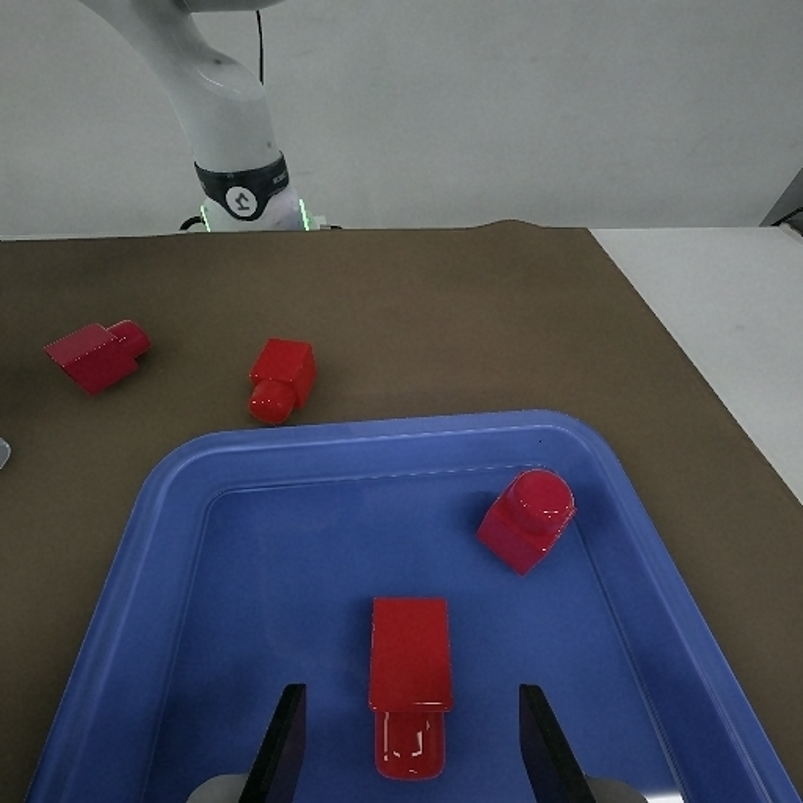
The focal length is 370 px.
Would the red block near <403, 715> make it through a 0.07 meters-wide passage? (Y/N) Y.
how far away is the red block near <403, 715> from the camera in this shot
Round it. It's about 0.14 meters away.
